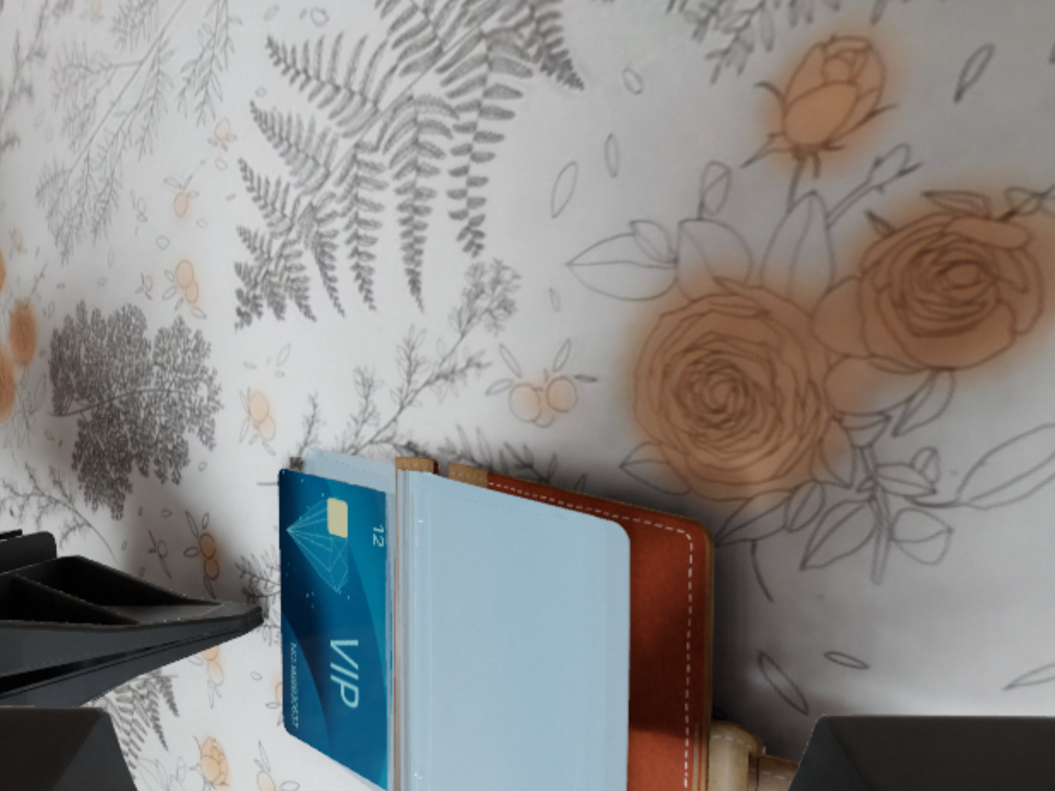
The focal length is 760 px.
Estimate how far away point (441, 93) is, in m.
0.190
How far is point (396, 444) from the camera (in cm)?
20.9
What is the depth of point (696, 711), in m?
0.148
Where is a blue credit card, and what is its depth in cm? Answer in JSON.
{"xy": [317, 675], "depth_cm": 23.0}
